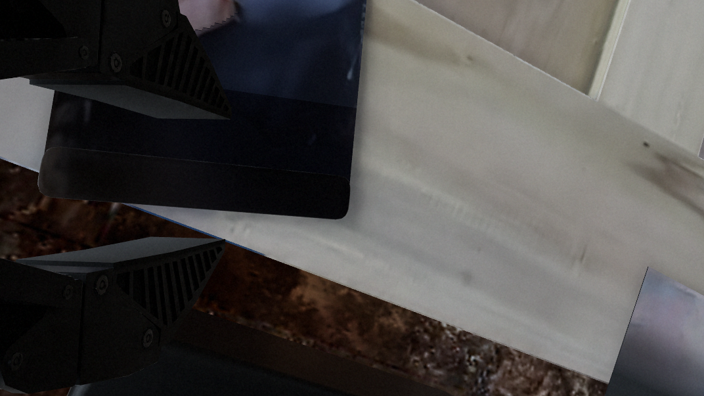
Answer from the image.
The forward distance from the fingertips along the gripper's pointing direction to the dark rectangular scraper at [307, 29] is five centimetres.
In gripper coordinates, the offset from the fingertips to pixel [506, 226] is twelve centimetres right, two centimetres down and ten centimetres forward.
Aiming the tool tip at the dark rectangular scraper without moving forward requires three centimetres right and seven centimetres up.
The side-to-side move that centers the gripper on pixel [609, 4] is nineteen centimetres right.
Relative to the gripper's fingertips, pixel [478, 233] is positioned eleven centimetres right, three centimetres down and nine centimetres forward.
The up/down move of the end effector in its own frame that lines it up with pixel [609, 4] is eleven centimetres up.
